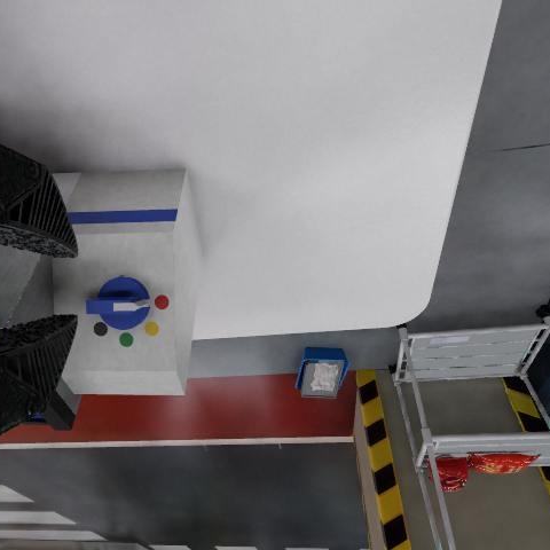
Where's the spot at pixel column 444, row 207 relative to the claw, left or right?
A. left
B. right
B.
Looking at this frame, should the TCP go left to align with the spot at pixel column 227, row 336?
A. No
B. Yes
A.
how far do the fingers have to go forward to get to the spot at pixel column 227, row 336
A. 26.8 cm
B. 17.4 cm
A.
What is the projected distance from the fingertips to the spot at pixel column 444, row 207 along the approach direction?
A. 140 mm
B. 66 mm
A.
